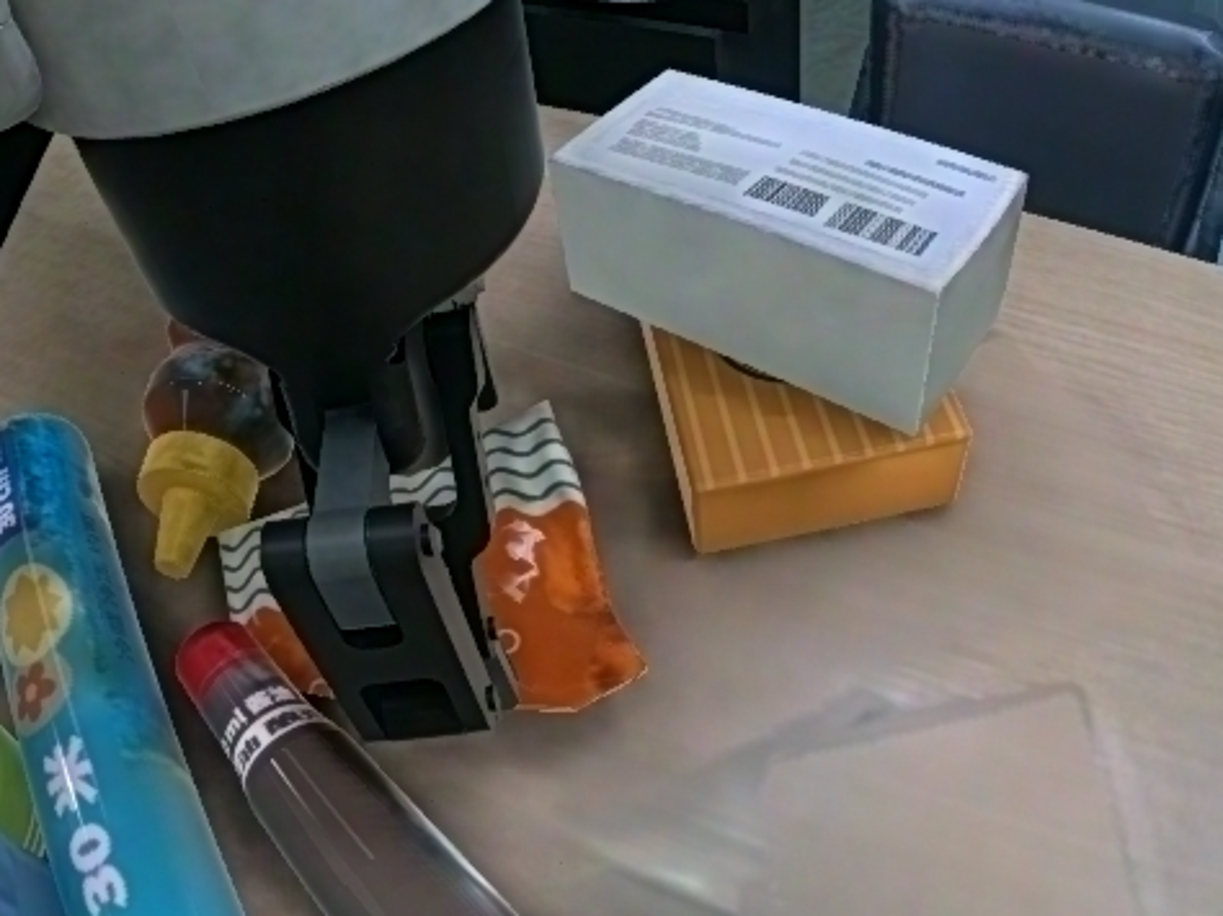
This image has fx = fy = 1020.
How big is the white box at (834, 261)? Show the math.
Physical span: about 13.8 cm
Endpoints: (549, 170), (998, 313)
Span in pixels = sqrt((998 - 549)^2 + (313 - 170)^2) = 471 px
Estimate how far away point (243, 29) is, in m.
0.100
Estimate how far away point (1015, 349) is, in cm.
34.3
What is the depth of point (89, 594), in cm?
25.0
